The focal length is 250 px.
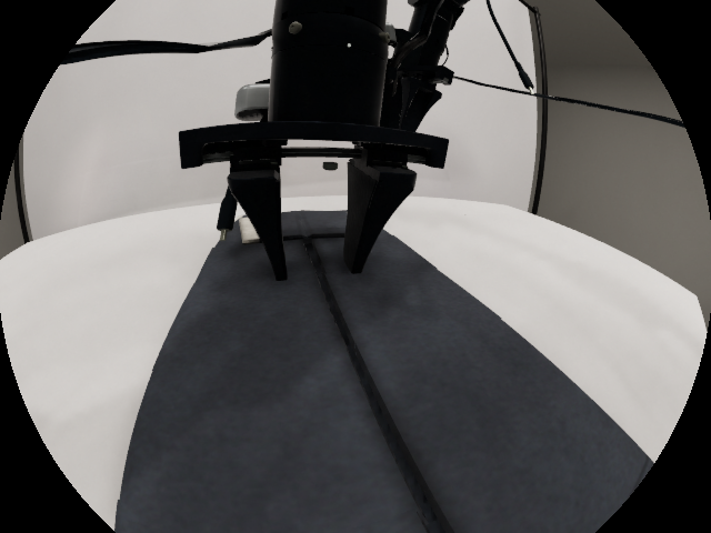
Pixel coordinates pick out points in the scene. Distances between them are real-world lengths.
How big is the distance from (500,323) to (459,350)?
3.6cm

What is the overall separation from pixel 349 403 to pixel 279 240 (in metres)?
0.09

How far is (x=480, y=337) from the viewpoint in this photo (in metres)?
0.10

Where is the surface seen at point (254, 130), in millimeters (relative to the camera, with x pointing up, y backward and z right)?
(57, -87, -42)

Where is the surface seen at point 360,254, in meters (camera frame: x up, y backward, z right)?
(0.007, -0.146, 0.003)

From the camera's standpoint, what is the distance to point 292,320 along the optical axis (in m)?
0.11

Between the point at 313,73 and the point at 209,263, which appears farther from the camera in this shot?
the point at 209,263

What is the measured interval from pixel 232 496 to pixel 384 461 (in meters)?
0.04

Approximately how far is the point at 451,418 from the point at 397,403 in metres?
0.02

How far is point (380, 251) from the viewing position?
19.5cm

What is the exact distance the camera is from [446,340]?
9.9 cm

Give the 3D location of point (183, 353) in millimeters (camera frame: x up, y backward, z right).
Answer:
(-35, -79, -70)

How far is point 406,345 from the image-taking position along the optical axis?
0.10m

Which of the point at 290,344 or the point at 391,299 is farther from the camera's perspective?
the point at 391,299

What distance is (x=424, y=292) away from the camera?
13.7 centimetres

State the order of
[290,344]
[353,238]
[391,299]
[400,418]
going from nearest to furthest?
[400,418]
[290,344]
[391,299]
[353,238]

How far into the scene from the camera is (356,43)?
0.231ft

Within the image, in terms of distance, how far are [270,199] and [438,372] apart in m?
0.10

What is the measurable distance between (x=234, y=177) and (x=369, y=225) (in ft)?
0.24

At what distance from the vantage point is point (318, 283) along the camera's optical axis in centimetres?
14.2

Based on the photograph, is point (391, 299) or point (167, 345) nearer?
point (167, 345)

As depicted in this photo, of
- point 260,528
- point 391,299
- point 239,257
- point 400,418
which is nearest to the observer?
point 260,528

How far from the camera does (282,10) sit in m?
0.06
